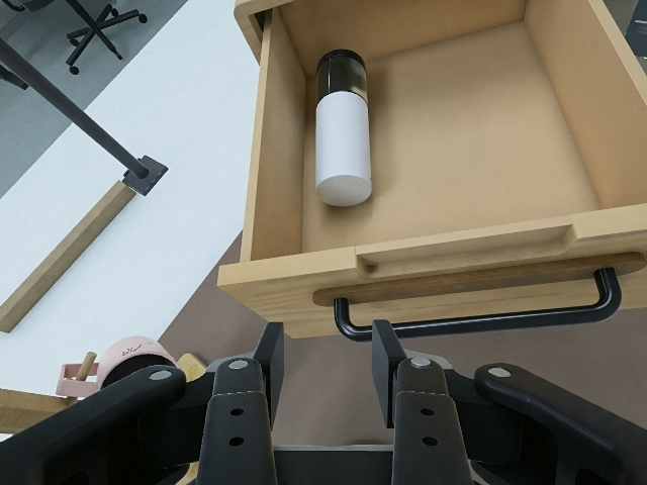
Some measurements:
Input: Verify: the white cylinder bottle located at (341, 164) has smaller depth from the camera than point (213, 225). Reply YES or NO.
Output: YES
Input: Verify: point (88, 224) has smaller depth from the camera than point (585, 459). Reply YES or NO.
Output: NO
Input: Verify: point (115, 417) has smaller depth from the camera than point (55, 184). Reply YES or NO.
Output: YES
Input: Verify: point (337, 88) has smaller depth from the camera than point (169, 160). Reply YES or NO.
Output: YES
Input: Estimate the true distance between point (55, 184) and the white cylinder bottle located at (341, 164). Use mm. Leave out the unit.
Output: 840
